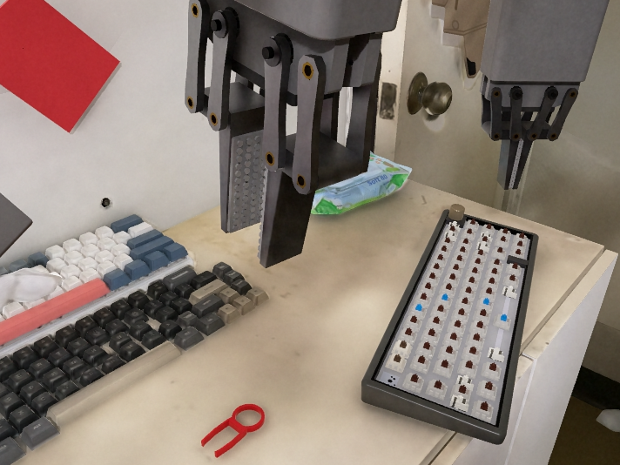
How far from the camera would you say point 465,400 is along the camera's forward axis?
18.32 inches

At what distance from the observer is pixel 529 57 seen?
0.547 meters

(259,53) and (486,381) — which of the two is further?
(486,381)

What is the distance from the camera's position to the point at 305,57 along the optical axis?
20.8cm

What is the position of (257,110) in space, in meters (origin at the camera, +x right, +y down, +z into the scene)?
(-0.025, -0.057, 0.273)

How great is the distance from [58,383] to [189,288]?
15.9cm

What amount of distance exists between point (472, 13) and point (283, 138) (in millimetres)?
843

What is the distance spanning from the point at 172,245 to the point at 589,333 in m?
0.523

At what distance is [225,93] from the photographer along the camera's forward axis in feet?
0.843

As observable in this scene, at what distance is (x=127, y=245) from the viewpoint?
25.16 inches

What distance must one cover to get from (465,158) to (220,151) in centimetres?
104.7

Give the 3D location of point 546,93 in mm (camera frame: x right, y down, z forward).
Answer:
(229, -134, 572)

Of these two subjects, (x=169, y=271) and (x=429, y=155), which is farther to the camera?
(x=429, y=155)

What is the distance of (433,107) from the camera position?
0.937 m

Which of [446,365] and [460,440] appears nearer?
[460,440]

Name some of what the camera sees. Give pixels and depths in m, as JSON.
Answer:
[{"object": "partly assembled keyboard", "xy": [491, 286], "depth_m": 0.601}, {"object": "white blue keyboard", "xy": [126, 261], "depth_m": 0.605}, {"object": "beige space bar keycap", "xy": [87, 400], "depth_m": 0.468}]

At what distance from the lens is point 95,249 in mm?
619

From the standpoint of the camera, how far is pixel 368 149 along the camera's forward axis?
243 millimetres
